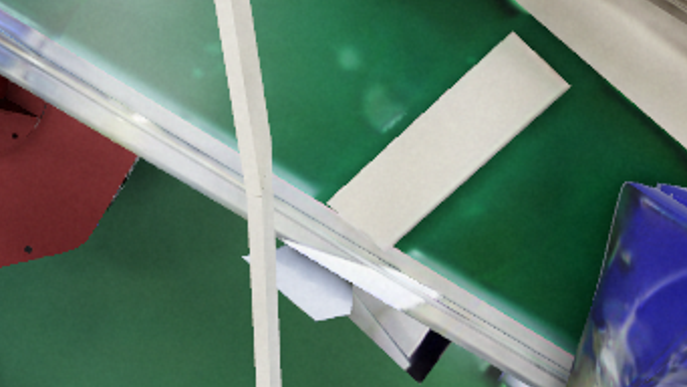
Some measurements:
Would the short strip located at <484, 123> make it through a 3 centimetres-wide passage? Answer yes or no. No
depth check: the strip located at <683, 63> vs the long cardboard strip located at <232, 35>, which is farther The strip
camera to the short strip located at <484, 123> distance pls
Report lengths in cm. 39.8 centimetres
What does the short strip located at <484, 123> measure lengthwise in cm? 14.5 centimetres
